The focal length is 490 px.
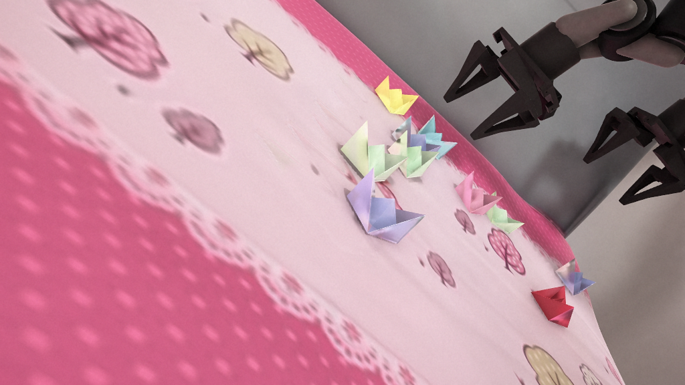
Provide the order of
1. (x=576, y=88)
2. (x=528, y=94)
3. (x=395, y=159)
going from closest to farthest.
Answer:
(x=395, y=159)
(x=528, y=94)
(x=576, y=88)

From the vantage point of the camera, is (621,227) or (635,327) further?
(635,327)

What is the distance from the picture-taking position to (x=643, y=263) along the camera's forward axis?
108.2 cm

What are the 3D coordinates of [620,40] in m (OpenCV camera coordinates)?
(0.291, -0.160, 0.515)

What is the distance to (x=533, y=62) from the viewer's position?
0.545m

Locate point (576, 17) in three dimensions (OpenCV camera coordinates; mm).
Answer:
(254, -191, 533)

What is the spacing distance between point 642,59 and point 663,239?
2.294 feet

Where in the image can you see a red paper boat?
(553,313)

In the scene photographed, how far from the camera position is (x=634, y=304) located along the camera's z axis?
111.9 cm

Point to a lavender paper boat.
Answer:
(401, 221)

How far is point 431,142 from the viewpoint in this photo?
1.983 feet

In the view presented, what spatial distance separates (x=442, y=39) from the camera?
749 millimetres

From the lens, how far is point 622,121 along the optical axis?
0.672 meters

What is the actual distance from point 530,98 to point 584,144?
1.086ft

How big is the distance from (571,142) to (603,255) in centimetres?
41.4

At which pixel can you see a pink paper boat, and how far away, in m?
(479,206), 0.588 m

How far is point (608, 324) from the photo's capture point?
1.144 metres

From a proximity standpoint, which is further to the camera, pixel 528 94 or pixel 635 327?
pixel 635 327

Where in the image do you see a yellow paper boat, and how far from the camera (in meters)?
[399, 101], 0.620 meters

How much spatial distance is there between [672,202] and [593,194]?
0.346 meters

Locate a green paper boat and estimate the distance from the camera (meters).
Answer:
[356, 152], 0.407 meters

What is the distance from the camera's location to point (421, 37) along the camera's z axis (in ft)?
2.448
